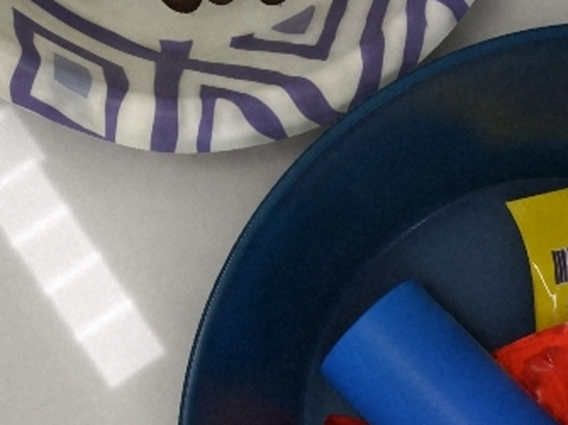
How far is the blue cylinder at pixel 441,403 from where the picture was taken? About 42.8 centimetres.
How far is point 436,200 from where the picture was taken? About 46.1 centimetres.
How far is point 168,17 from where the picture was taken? About 46.4 centimetres.
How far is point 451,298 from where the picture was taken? About 46.7 centimetres.
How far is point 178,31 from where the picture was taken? About 46.3 centimetres.
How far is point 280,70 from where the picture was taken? About 43.9 centimetres.
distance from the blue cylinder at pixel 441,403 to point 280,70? That's roughly 8.0 centimetres.
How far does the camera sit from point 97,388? The depth is 46.6 centimetres.
